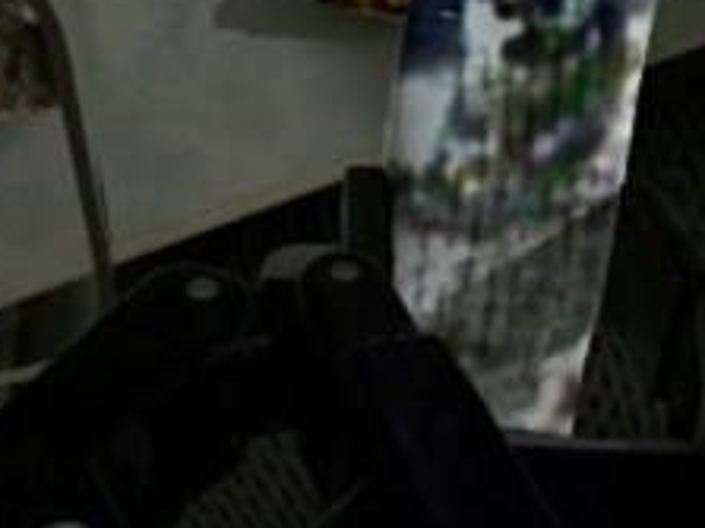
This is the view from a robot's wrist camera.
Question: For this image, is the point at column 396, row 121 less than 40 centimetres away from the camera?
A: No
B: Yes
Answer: B: Yes

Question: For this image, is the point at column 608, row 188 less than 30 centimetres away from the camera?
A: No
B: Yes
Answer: B: Yes

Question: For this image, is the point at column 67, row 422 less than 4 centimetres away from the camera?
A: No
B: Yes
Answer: A: No

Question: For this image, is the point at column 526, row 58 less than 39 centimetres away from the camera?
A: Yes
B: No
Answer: A: Yes

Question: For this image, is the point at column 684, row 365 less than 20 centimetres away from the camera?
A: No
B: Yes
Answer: B: Yes

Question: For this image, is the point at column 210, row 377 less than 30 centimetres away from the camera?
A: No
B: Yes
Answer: B: Yes

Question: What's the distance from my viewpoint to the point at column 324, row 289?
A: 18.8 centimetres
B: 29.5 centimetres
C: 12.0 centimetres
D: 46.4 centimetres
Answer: C: 12.0 centimetres

